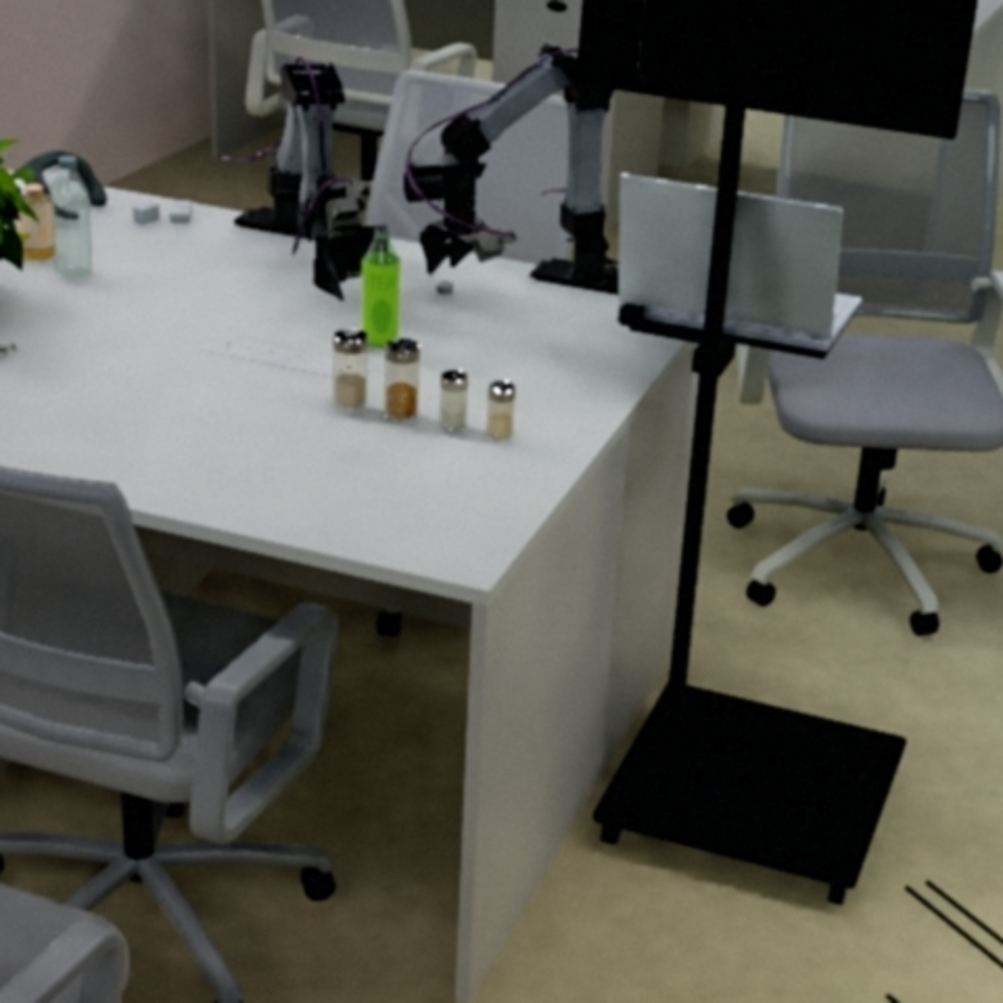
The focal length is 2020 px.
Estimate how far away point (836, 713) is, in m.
3.888
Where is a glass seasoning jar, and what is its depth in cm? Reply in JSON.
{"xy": [356, 379], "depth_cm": 322.6}
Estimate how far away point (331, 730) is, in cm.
376.8
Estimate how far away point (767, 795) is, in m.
3.517
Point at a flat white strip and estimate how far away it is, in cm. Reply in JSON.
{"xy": [270, 356], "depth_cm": 342.8}
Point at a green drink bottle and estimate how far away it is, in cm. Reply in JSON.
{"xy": [385, 301], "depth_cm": 343.0}
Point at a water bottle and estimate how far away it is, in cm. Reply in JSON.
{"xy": [76, 226], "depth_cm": 365.0}
